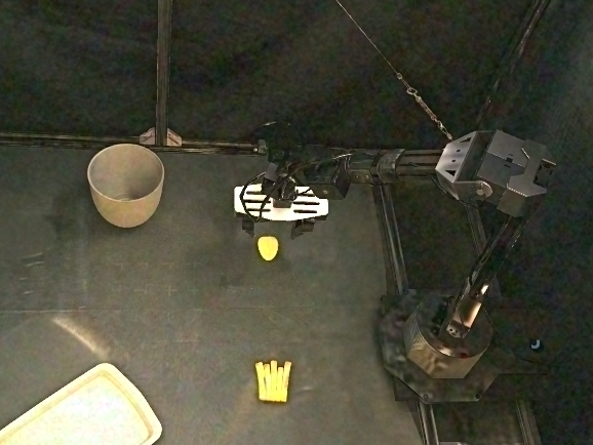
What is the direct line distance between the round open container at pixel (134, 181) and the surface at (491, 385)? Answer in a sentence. The round open container at pixel (134, 181) and the surface at (491, 385) are 0.70 meters apart.
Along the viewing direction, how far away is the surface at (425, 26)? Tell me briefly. The depth of the surface at (425, 26) is 1.27 meters.
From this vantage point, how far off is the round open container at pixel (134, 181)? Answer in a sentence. Along the camera's viewing axis, the round open container at pixel (134, 181) is 1.34 meters out.
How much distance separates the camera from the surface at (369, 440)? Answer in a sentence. From the look of it, the surface at (369, 440) is 1.16 meters from the camera.
